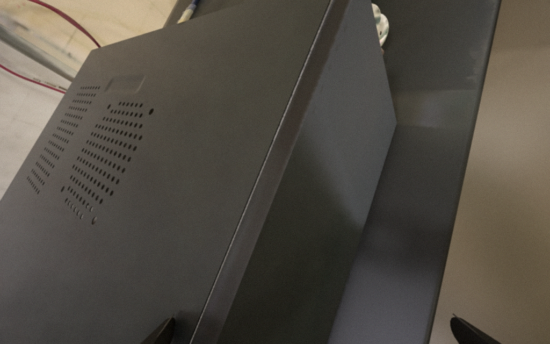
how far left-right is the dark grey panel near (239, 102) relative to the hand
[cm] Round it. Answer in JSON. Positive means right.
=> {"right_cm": -3}
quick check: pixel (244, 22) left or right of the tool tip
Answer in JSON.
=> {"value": "left"}
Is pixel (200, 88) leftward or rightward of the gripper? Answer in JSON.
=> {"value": "left"}
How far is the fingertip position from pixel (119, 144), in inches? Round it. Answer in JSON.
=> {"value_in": 6}
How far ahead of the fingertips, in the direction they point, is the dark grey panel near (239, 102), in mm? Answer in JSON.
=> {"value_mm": 33}
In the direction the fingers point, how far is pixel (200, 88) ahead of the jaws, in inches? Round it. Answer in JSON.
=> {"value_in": 2}
